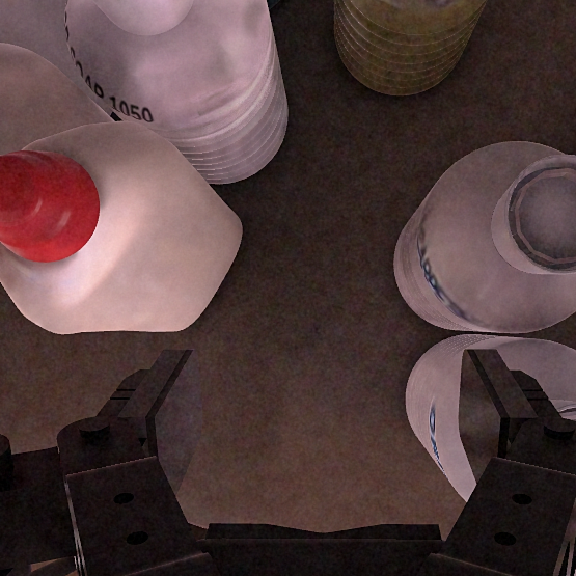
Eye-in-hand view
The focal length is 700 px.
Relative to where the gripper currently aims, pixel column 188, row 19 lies 60 mm left and 90 mm up.
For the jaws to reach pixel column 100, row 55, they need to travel 100 mm left, 77 mm up and 173 mm forward.
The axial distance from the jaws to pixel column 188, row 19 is 165 mm.
